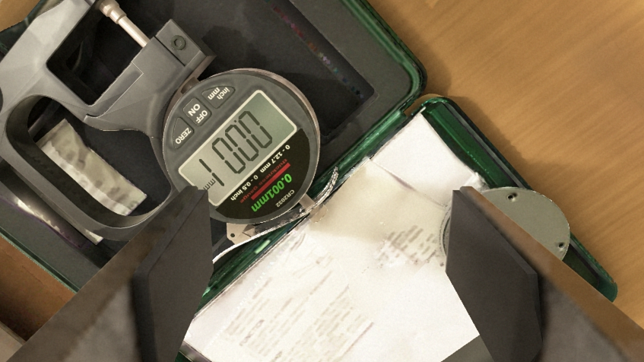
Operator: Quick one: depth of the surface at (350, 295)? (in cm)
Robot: 21.1 centimeters
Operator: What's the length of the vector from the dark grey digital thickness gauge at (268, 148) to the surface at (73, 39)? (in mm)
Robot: 82 millimeters
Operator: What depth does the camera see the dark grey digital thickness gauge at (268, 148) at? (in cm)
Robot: 15.5 centimeters
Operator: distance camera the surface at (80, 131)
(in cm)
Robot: 18.9 centimeters
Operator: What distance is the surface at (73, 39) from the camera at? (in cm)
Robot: 15.9 centimeters
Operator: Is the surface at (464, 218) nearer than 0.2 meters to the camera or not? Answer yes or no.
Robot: Yes
